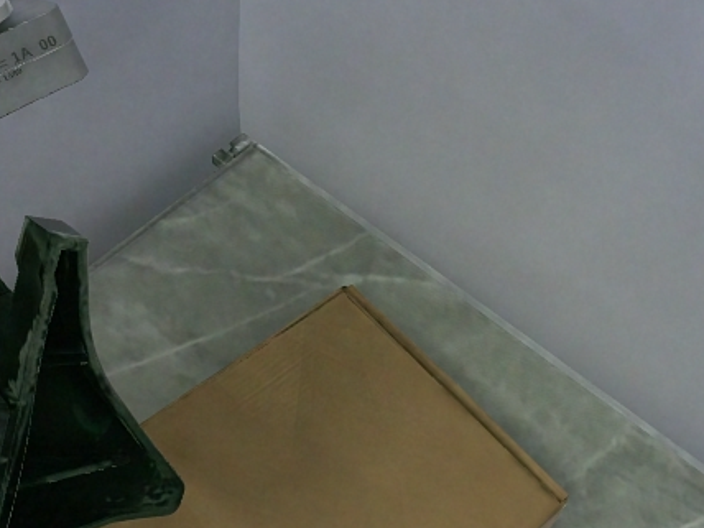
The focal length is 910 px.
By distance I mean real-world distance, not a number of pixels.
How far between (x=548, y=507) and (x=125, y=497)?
0.831 ft

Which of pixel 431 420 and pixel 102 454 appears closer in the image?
pixel 102 454

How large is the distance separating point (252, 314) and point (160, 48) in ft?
0.62

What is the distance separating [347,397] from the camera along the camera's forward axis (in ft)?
1.70

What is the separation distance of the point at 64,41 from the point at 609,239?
35.5cm

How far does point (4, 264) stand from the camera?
611 mm

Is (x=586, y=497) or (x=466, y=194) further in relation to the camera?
(x=466, y=194)

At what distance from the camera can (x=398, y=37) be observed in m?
0.56

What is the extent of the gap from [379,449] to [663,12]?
0.878 ft

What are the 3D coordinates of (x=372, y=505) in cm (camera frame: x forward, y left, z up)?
(48.0, -1.1, -12.7)

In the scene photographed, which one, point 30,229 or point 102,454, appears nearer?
point 30,229

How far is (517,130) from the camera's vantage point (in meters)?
0.54

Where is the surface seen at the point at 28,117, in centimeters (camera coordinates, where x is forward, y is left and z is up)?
(55.3, 19.3, 8.8)

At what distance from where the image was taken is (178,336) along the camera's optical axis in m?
0.61

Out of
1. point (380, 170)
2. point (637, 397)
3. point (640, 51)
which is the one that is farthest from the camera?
point (380, 170)

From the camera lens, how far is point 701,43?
415mm

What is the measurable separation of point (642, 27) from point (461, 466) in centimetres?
24.7

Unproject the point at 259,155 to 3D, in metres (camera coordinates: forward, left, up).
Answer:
(0.705, 0.071, 0.084)

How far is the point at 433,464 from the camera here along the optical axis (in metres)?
0.50

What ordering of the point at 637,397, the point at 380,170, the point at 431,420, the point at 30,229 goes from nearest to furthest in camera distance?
the point at 30,229 → the point at 431,420 → the point at 637,397 → the point at 380,170

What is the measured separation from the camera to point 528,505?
48.4 cm

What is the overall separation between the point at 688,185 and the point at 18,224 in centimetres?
41.3

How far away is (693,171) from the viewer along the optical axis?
461 millimetres
